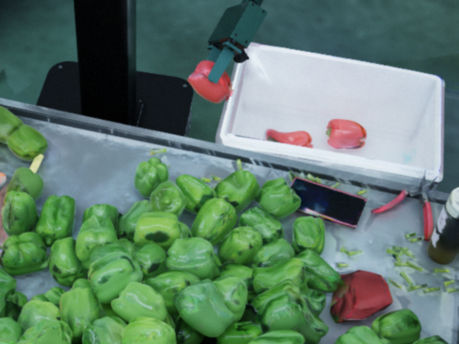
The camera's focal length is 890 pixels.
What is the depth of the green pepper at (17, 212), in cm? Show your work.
Real size ≈ 7.1 cm
Edges: (1, 215), (36, 209)
Apparent size = √((36 − 1)² + (215 − 209)²) = 36 px
Depth = focal length × real size / apparent size = 890 × 7.1 / 36 = 175.5 cm
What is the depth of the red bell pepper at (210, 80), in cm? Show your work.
Real size ≈ 8.9 cm
Edges: (195, 69), (228, 95)
Apparent size = √((228 − 195)² + (95 − 69)²) = 42 px
Depth = focal length × real size / apparent size = 890 × 8.9 / 42 = 188.6 cm
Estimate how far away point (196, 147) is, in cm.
207.0
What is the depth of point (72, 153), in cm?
206.5
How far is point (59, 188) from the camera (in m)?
2.000
